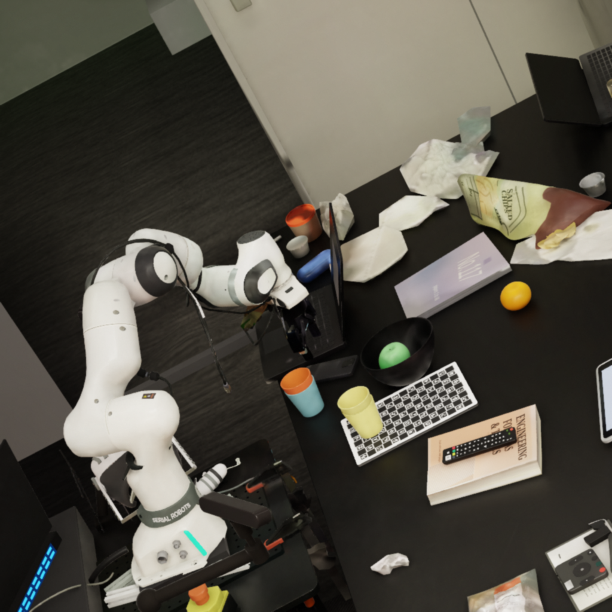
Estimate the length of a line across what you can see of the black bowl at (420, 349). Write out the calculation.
Actual span ≈ 17.4 cm
Edge pixels: (367, 370), (434, 337)
Span in pixels = √((434 − 367)² + (370 − 337)²) = 75 px
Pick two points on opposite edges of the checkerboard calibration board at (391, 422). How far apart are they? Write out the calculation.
Actual span ≈ 30.1 cm
Edge pixels: (349, 444), (467, 383)
Span in pixels = √((467 − 349)² + (444 − 383)²) = 133 px
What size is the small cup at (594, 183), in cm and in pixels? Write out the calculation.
Actual span ≈ 6.2 cm
Edge pixels: (586, 192), (604, 175)
Span in pixels = √((604 − 586)² + (192 − 175)²) = 25 px
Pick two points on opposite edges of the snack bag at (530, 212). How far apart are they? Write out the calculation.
Actual span ≈ 14.0 cm
Edge pixels: (526, 237), (535, 183)
Span in pixels = √((535 − 526)² + (237 − 183)²) = 55 px
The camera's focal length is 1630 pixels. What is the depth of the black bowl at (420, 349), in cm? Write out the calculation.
Distance from the camera = focal length × actual span / span in pixels = 1630 × 17.4 / 75 = 378.2 cm
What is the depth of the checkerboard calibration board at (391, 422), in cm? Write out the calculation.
Distance from the camera = focal length × actual span / span in pixels = 1630 × 30.1 / 133 = 368.9 cm
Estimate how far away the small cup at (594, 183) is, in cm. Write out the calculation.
Distance from the camera = focal length × actual span / span in pixels = 1630 × 6.2 / 25 = 404.2 cm
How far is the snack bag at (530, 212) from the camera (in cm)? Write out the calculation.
Distance from the camera = focal length × actual span / span in pixels = 1630 × 14.0 / 55 = 414.9 cm
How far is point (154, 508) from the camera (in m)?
3.34
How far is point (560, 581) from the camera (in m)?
3.02
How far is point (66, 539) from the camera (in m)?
3.58
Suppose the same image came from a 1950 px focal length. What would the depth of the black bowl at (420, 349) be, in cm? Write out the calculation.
Distance from the camera = focal length × actual span / span in pixels = 1950 × 17.4 / 75 = 452.4 cm
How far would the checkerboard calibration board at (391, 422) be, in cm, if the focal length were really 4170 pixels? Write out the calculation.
Distance from the camera = focal length × actual span / span in pixels = 4170 × 30.1 / 133 = 943.7 cm
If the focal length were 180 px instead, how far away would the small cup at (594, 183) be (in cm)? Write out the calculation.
Distance from the camera = focal length × actual span / span in pixels = 180 × 6.2 / 25 = 44.6 cm
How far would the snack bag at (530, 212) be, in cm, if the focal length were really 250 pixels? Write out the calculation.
Distance from the camera = focal length × actual span / span in pixels = 250 × 14.0 / 55 = 63.6 cm
